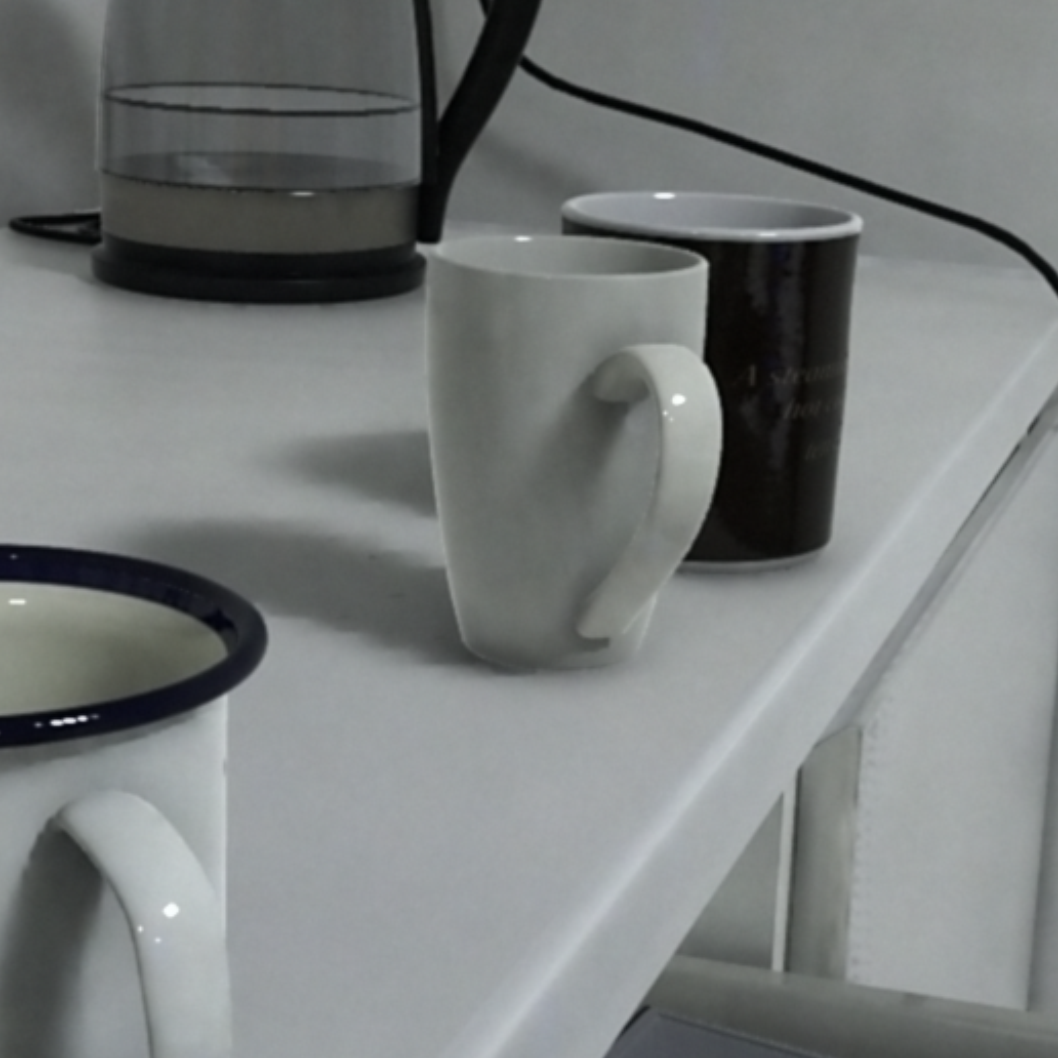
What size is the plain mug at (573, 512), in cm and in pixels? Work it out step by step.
True span: about 11.7 cm
Endpoints: (573, 236), (573, 670)
Span in pixels = 670 - 236 = 434 px
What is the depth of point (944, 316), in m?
1.19
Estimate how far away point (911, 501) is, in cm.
81.4
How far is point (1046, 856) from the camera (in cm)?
139.7
